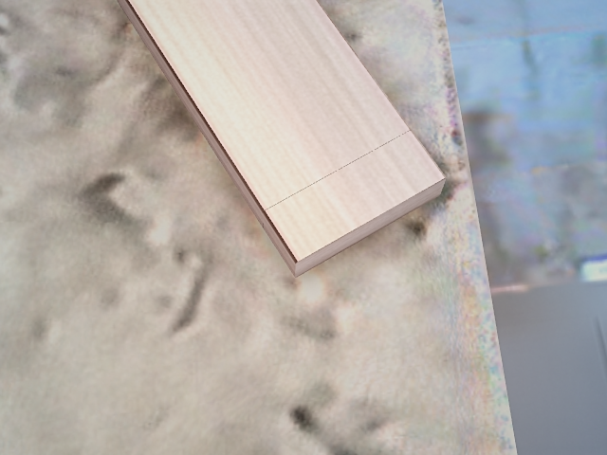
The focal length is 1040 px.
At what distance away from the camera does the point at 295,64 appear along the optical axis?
1.457 feet

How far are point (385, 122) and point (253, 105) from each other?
5.6 cm

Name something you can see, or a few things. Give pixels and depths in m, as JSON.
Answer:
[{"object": "wooden block", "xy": [325, 202], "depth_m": 0.420}]

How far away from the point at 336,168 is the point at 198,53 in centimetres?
7.9

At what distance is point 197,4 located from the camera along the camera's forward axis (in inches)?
17.89

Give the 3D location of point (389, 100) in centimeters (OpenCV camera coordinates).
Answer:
(3.6, -5.4, 43.9)

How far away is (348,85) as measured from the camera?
0.44 meters

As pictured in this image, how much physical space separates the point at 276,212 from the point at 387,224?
0.163 feet

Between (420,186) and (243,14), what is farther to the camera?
(243,14)

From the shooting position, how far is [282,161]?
42.7 cm

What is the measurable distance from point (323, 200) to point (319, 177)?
0.034 feet

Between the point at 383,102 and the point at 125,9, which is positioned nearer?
the point at 383,102

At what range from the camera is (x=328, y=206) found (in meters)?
0.42

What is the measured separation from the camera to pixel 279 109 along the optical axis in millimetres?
436

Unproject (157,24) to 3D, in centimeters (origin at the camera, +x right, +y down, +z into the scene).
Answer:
(-6.3, -8.8, 45.0)

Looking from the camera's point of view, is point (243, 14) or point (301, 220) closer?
point (301, 220)

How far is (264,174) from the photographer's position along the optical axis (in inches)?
16.71

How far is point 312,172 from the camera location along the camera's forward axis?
16.75 inches
